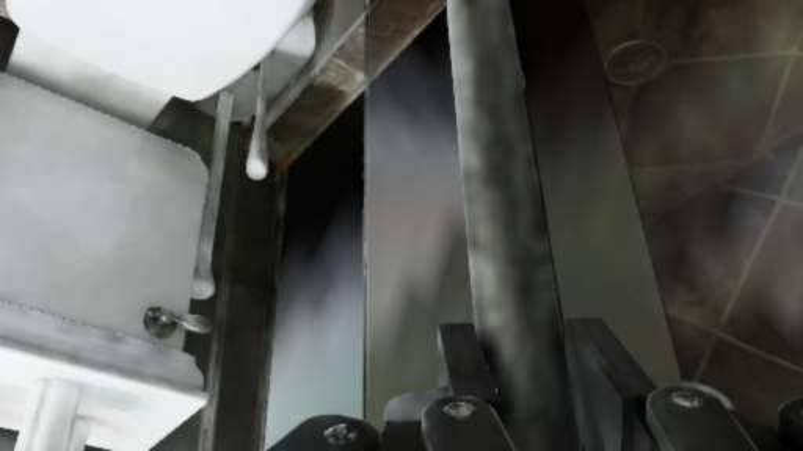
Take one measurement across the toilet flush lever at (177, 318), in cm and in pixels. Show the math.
Physical span: about 8.2 cm
Endpoints: (147, 309), (211, 328)
Span in pixels = sqrt((211 - 147)^2 + (328 - 309)^2) = 67 px
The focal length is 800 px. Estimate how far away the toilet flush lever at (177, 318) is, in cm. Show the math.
Depth = focal length * physical span / span in pixels = 800 * 8.2 / 67 = 97.9 cm
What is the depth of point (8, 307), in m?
0.91
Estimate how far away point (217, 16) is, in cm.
97.2
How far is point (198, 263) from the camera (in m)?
1.21
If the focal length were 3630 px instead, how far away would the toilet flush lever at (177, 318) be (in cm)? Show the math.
Depth = focal length * physical span / span in pixels = 3630 * 8.2 / 67 = 444.3 cm
